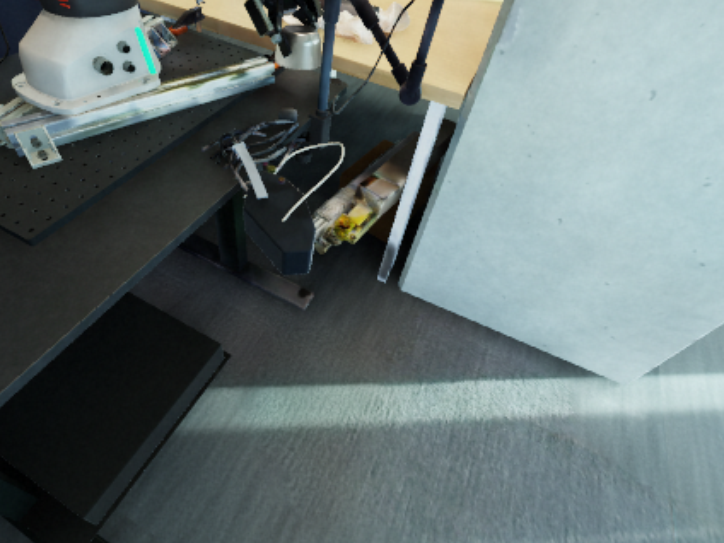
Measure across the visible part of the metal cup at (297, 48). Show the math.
True span ≈ 7.7 cm
Opposite edges: (297, 24), (297, 69)
Span in the image = 69 - 24 = 45 px
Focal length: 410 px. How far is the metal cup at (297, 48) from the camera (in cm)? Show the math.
Depth = focal length × true span / span in the image = 410 × 7.7 / 45 = 70.2 cm
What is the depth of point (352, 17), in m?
1.071
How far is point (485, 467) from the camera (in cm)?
108.3
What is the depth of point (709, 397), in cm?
128.7
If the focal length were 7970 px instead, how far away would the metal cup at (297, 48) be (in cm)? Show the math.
Depth = focal length × true span / span in the image = 7970 × 7.7 / 45 = 1363.8 cm
